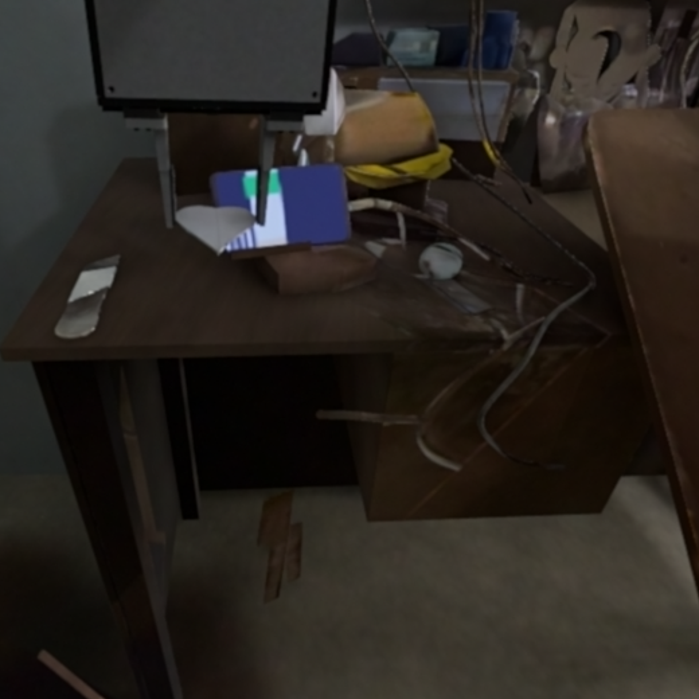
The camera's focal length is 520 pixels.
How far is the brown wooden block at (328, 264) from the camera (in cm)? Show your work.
Actual span ≈ 11.4 cm
Edges: (259, 270), (377, 261)
Span in the image = √((377 - 259)² + (270 - 261)²) = 118 px
Depth = focal length · actual span / span in the image = 520 · 11.4 / 118 = 50.2 cm
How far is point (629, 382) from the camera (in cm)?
47.5
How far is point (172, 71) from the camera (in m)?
0.334
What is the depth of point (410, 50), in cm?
67.7
